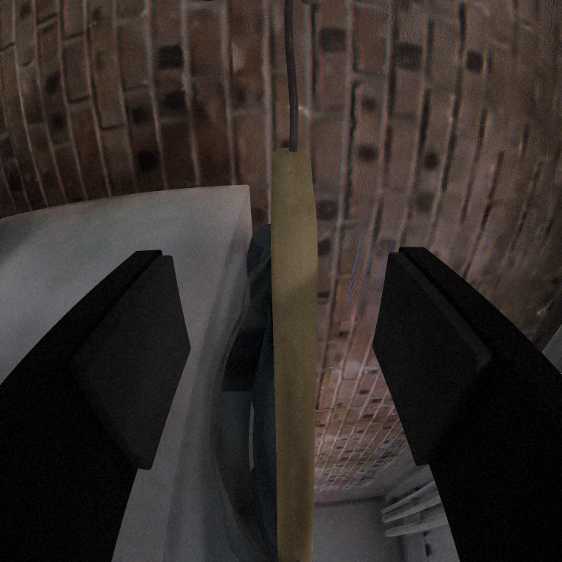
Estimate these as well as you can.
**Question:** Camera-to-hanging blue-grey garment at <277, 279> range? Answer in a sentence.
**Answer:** The camera is 7.9 cm from the hanging blue-grey garment at <277, 279>.

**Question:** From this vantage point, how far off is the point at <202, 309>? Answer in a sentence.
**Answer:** Its depth is about 18.9 cm.

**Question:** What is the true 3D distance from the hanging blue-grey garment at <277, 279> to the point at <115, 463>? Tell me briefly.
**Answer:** Approximately 5.9 cm.

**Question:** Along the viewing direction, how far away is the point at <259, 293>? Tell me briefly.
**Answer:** Roughly 27.7 cm from the viewpoint.

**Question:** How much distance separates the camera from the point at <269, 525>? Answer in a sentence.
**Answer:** Its depth is about 11.0 cm.

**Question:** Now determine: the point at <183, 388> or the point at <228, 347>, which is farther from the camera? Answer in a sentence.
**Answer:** The farther one is the point at <228, 347>.

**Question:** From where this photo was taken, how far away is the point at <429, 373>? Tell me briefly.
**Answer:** 4.1 cm, roughly.

